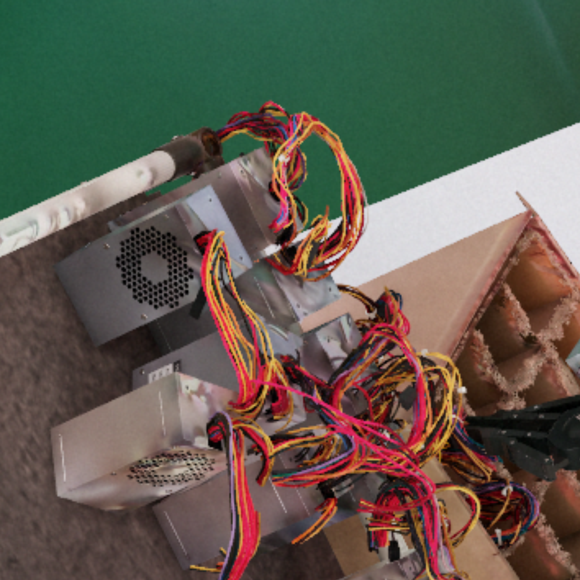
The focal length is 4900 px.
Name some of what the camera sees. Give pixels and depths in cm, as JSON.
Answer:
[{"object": "power supply", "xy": [166, 258], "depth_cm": 433.0}]

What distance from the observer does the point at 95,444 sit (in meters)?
4.26

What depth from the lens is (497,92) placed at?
649.4 cm

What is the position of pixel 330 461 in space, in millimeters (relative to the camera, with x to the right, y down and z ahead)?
(35, 148, 4234)

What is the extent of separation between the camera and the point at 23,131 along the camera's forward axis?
18.639 feet

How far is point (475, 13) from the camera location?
21.396 ft

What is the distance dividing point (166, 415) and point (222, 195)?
0.903 feet

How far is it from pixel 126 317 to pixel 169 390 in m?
0.17

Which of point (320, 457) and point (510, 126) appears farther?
point (510, 126)

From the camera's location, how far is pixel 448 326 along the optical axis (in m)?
4.71

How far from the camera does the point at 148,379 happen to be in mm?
4403

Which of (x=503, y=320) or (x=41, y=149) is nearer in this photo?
(x=503, y=320)

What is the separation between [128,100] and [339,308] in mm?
961

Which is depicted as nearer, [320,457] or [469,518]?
[320,457]

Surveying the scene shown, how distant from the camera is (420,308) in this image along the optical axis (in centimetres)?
480.6

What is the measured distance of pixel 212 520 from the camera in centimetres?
434.4

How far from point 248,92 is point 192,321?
5.378 ft

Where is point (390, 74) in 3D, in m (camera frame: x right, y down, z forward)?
(0.130, -0.278, 6.313)
